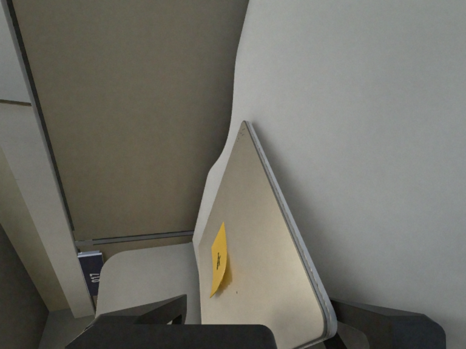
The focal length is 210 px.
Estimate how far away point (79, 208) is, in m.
0.43
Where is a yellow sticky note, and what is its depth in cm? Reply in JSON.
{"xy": [216, 251], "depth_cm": 30.7}
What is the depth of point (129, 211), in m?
0.48
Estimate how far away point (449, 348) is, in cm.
9.2
